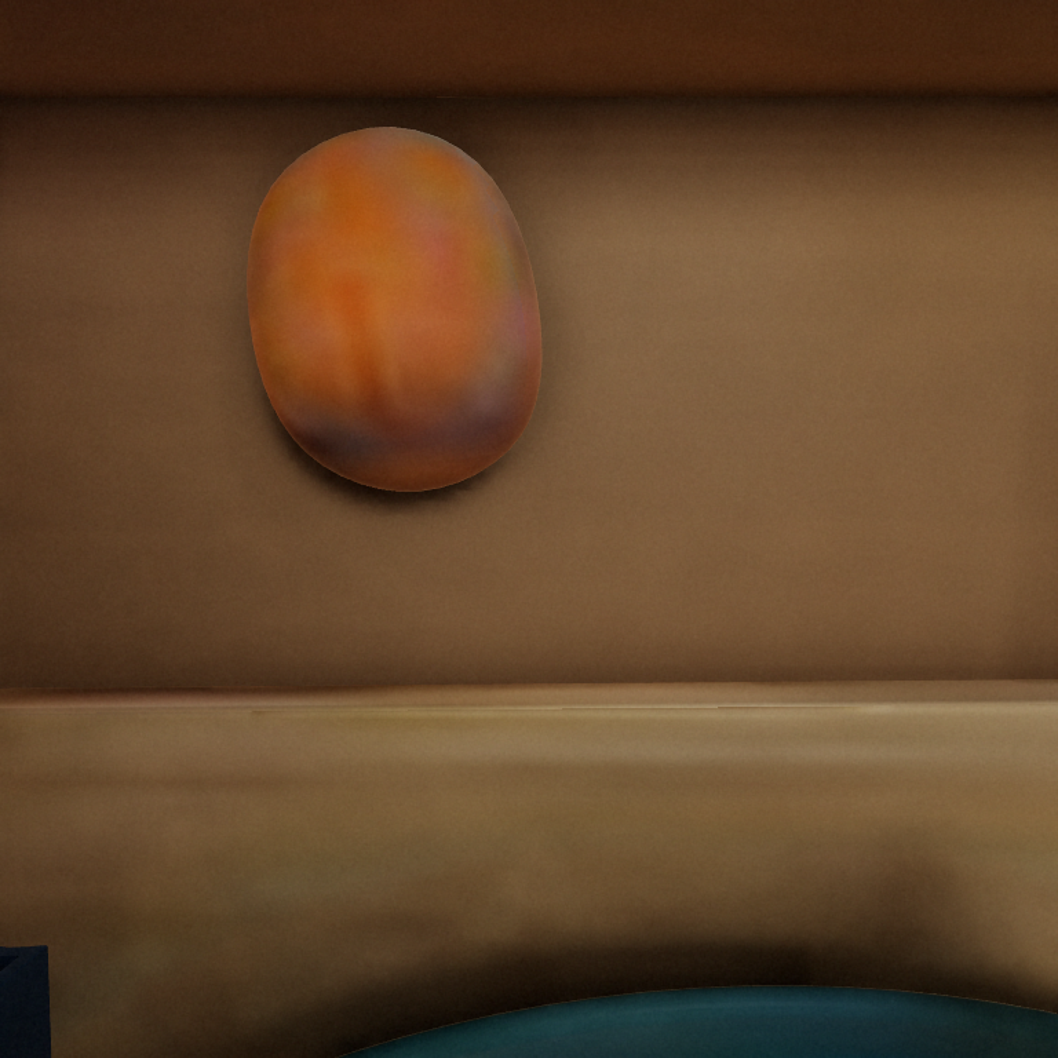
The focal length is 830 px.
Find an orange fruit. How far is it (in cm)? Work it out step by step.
Location: (376, 296)
Edge pixels: (365, 128), (421, 491)
Size in the image = sqrt((421 - 365)**2 + (491 - 128)**2) = 367 px
Real size ~ 7.0 cm
Distance from the camera = focal length * real size / size in the image = 830 * 7.0 / 367 = 15.8 cm
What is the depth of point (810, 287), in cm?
19.7
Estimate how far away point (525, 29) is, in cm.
15.9
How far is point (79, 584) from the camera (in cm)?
20.5
